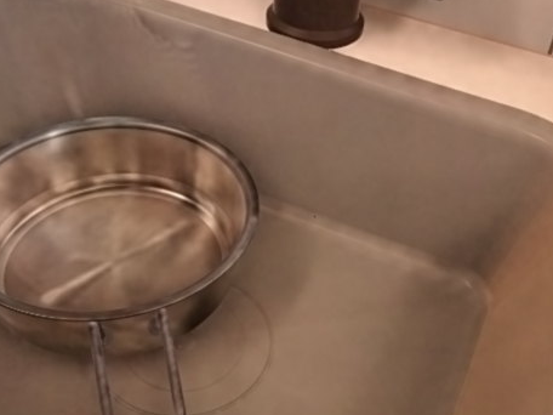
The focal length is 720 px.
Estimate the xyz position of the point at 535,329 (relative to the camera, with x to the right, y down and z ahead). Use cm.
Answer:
(6.9, 3.2, 18.6)

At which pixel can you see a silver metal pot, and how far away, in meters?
(170, 236), 0.273 meters

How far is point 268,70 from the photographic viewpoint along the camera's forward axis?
251mm

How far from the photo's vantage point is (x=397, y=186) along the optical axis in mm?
253

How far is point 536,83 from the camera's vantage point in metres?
0.249

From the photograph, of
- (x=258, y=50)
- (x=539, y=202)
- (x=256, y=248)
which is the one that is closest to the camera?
(x=539, y=202)

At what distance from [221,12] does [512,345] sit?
0.529 feet

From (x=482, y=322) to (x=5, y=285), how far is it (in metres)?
0.164

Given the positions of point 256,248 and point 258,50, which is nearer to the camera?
point 258,50

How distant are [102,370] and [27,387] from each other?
4.1 centimetres

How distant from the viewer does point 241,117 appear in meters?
0.268

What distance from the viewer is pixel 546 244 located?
21.8 cm

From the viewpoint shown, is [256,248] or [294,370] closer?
[294,370]

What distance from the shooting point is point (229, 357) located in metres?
0.233

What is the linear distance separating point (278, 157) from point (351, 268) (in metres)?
0.050

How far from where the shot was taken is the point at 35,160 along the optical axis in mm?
270

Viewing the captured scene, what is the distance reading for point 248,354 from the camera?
23.4cm

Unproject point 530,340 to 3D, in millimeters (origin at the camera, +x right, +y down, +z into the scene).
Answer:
(67, 35, 185)
